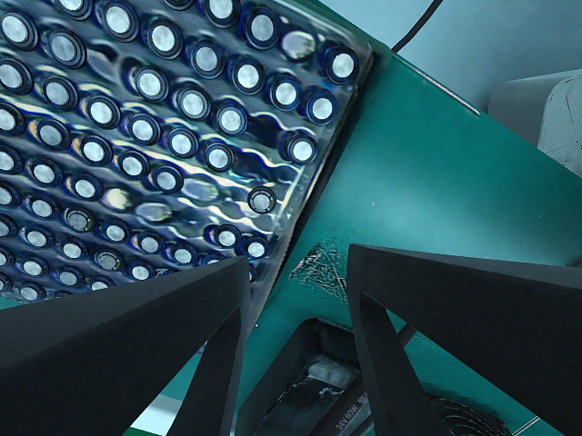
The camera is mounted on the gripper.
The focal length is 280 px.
Which one is less deep in the scene, the clear plastic tray at (168,213) or pixel (260,415)?
Answer:
The clear plastic tray at (168,213)
From where the camera sits, does the small round speaker at (258,198) lie nearer than pixel (399,283)? True or false?
Answer:
False
What's the depth of the dark blue round component at (85,183) in this frame?
Answer:
5.7 in
